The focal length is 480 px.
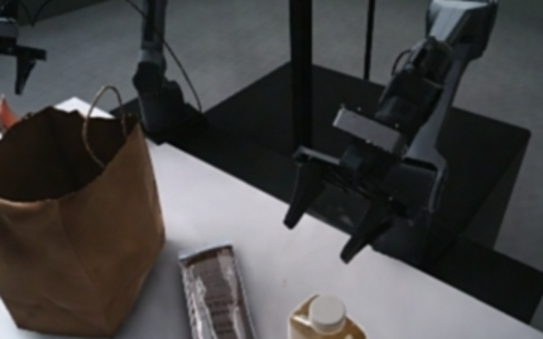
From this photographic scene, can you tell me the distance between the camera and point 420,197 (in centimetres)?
70.6

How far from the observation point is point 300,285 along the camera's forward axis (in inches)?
29.59

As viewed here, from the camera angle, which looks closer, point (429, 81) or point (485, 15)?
point (429, 81)

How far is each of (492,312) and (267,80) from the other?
0.924 m

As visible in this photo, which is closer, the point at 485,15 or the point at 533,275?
the point at 485,15

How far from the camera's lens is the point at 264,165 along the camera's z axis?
3.422ft

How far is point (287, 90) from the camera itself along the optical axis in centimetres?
136.4

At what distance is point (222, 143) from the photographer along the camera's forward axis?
1119 mm

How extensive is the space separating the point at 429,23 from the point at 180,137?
23.62 inches

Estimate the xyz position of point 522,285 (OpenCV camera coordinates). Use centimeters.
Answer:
(39.7, 18.3, 76.3)

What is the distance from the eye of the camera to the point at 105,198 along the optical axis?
599 millimetres

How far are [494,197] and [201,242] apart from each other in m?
0.654

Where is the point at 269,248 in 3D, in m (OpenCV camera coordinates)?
(-0.003, 0.133, 0.817)

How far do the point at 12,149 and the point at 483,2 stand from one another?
2.376 ft

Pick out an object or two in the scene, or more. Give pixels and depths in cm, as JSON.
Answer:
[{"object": "brown paper bag", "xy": [57, 243], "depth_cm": 57.4}]

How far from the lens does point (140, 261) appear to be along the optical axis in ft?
2.297

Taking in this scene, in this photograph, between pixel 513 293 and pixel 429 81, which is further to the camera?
pixel 513 293

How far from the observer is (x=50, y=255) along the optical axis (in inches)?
23.43
